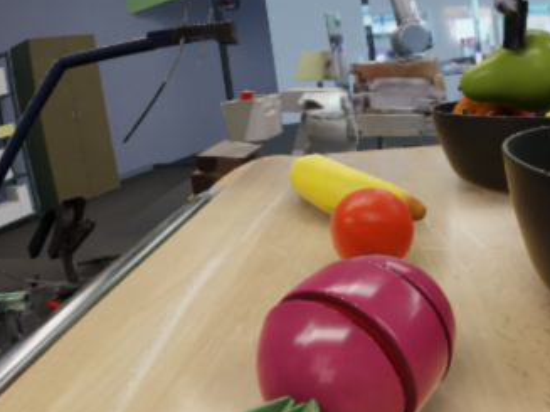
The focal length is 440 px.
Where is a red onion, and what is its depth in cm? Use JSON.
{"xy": [306, 389], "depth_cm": 9.9}
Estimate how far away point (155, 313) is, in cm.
21.5
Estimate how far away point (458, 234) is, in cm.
25.4
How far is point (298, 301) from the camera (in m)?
0.112
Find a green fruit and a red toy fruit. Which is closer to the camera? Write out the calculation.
Green fruit: pixel (523, 79), depth ~ 26.2 cm
Red toy fruit: pixel (387, 226), depth ~ 20.0 cm
Comparison: 20.0 < 26.2
Closer: red toy fruit
